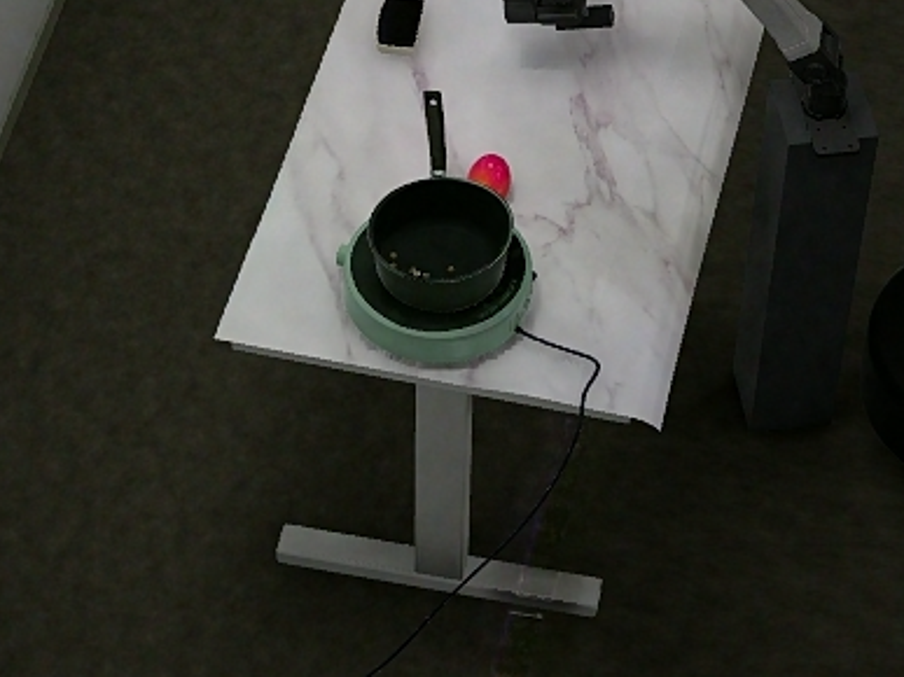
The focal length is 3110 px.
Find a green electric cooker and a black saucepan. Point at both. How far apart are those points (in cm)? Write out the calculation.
Green electric cooker: pixel (419, 337), depth ~ 442.7 cm
Black saucepan: pixel (442, 236), depth ~ 454.1 cm
Offset in the image plane ~ 14.7 cm
Depth offset = 454.1 - 442.7 = 11.4 cm
Distance = sqrt(offset in the image plane**2 + depth offset**2) = sqrt(14.7**2 + 11.4**2) = 18.6 cm
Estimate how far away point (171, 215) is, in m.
5.635
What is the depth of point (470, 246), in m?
4.528
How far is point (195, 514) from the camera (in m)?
5.183
